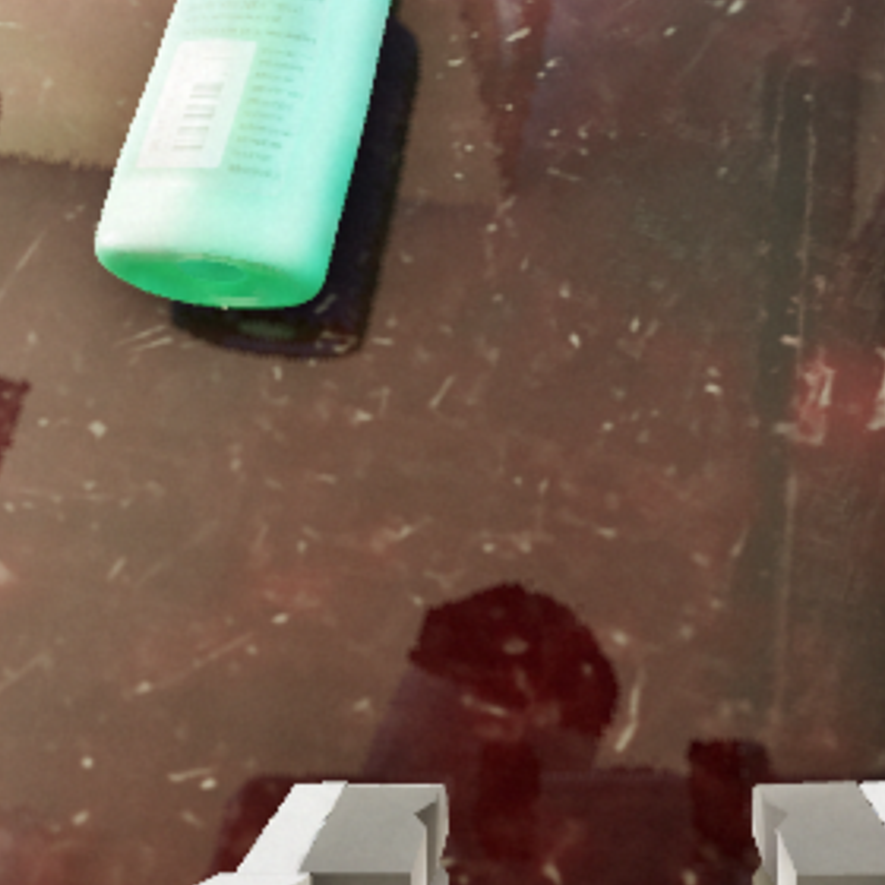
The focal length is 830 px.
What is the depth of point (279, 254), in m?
0.134
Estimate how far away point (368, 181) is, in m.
0.163
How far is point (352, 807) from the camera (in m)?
0.077
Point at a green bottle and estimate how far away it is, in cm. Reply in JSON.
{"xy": [267, 181], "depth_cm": 13.6}
